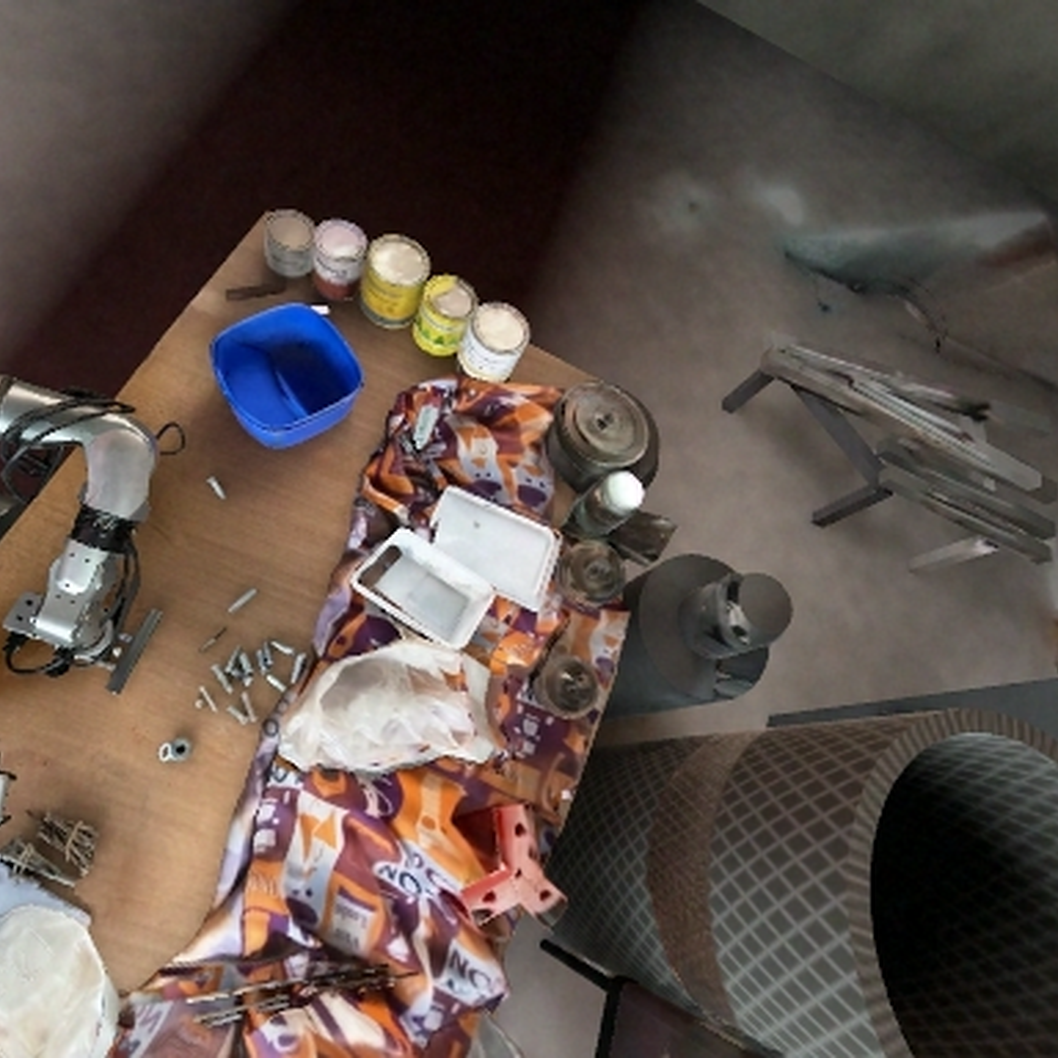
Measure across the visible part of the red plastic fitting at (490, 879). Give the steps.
Actual span ≈ 11.4 cm
Endpoints: (460, 891), (539, 861)
Span in pixels = √((539 - 460)² + (891 - 861)²) = 85 px
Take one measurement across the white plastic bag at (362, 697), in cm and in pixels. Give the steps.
Actual span ≈ 28.0 cm
Endpoints: (295, 700), (484, 693)
Span in pixels = √((484 - 295)² + (700 - 693)²) = 189 px
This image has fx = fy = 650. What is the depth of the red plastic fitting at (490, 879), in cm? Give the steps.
Distance from the camera = focal length · actual span / span in pixels = 650 · 11.4 / 85 = 87.2 cm
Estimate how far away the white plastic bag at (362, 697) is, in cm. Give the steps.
Distance from the camera = focal length · actual span / span in pixels = 650 · 28.0 / 189 = 96.3 cm
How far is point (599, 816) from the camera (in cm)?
129.7
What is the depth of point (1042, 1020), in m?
0.883
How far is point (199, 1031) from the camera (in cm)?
76.2
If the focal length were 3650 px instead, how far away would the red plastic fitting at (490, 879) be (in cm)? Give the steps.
Distance from the camera = focal length · actual span / span in pixels = 3650 · 11.4 / 85 = 489.5 cm
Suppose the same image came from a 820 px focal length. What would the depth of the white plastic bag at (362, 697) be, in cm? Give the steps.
Distance from the camera = focal length · actual span / span in pixels = 820 · 28.0 / 189 = 121.5 cm
